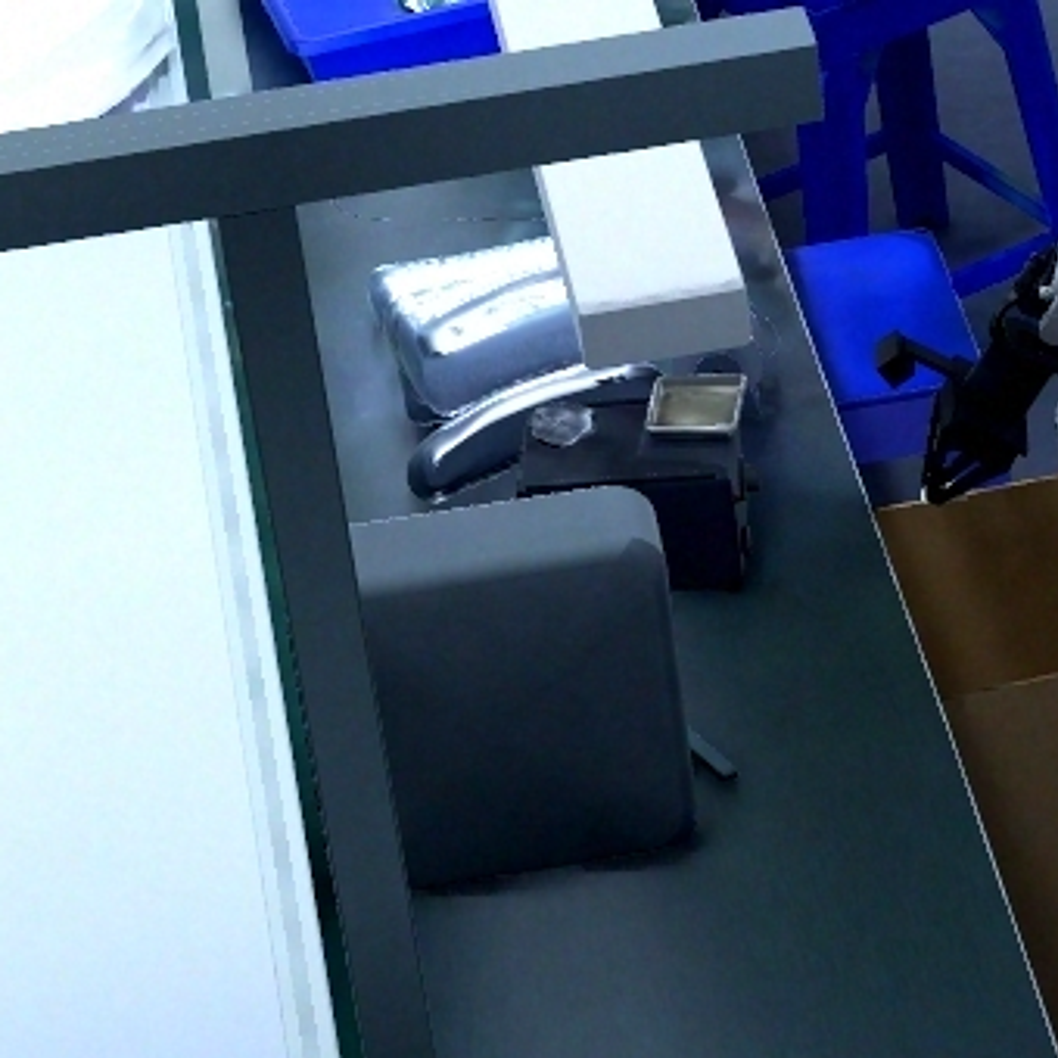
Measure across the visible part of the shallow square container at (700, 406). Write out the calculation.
Actual span ≈ 6.7 cm
Endpoints: (651, 406), (739, 406)
Span in pixels = 739 - 651 = 88 px
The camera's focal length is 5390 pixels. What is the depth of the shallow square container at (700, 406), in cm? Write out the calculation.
Distance from the camera = focal length × actual span / span in pixels = 5390 × 6.7 / 88 = 410.4 cm
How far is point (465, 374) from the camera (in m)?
4.12
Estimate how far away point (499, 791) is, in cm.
366.9
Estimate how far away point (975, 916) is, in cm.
364.7
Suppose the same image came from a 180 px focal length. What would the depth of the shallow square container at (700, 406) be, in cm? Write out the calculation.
Distance from the camera = focal length × actual span / span in pixels = 180 × 6.7 / 88 = 13.7 cm
